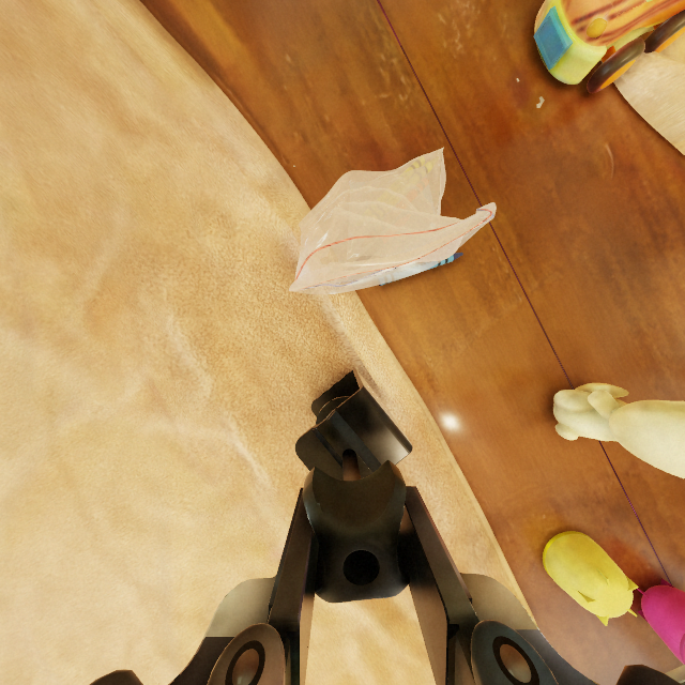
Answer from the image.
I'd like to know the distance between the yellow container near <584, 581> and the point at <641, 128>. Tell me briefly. Looks like 0.425 metres.
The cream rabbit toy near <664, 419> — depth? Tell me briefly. Maybe 0.126 metres.
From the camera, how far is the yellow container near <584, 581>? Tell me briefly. Around 0.181 metres.
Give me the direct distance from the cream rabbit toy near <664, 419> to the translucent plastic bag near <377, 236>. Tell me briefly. 0.218 metres
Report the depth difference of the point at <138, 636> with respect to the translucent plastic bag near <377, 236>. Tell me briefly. Approximately 0.080 metres.
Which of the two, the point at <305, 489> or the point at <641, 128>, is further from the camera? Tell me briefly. It's the point at <641, 128>.
